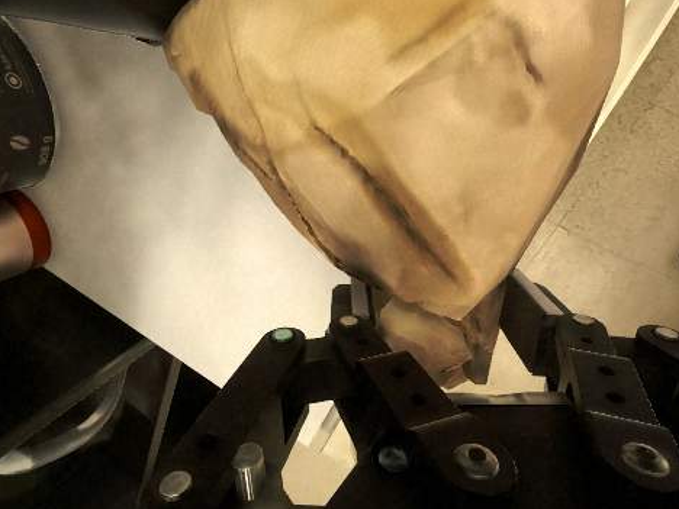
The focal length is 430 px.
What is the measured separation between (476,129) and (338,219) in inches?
1.73

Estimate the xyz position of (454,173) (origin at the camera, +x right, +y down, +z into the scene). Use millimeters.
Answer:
(31, -22, 114)

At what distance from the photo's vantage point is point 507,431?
0.275ft

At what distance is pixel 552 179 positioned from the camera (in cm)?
12.6

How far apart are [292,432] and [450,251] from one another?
66 millimetres

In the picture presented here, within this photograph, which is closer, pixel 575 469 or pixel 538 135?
pixel 575 469

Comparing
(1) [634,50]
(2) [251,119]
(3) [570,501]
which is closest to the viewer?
(3) [570,501]

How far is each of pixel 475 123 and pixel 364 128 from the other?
0.028 m

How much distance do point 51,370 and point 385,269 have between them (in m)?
0.381

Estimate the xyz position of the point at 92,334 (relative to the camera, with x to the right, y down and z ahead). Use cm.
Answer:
(-24.9, 8.0, 42.6)

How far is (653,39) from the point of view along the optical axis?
0.721 ft

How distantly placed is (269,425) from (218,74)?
107 millimetres

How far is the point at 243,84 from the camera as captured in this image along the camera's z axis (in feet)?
0.410

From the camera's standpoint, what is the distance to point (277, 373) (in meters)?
0.100

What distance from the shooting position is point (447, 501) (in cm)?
6.4

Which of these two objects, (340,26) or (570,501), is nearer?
(570,501)

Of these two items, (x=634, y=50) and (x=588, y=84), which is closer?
(x=588, y=84)

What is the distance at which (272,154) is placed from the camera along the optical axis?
4.62 inches

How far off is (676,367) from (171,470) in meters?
0.115

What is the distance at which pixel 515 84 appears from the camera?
10.7cm

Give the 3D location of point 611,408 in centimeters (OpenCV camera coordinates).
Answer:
(5.1, 2.9, 8.0)

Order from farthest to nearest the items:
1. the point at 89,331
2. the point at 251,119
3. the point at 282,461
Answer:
the point at 89,331
the point at 251,119
the point at 282,461

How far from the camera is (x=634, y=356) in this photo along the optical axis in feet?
0.362
